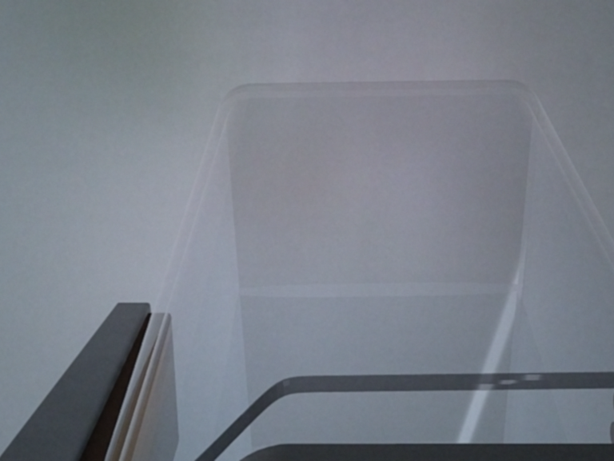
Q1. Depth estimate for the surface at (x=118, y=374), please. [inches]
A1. Around 4.4 in.

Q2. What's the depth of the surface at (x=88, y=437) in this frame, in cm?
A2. About 9.9 cm.

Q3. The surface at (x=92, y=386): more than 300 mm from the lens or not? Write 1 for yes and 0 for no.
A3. 0

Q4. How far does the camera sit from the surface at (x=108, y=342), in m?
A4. The surface at (x=108, y=342) sits about 0.118 m away.

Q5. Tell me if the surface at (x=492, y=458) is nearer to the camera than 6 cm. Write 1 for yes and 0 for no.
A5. 1

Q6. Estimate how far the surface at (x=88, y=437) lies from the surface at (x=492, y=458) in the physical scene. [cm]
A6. Estimated: 7.7 cm.

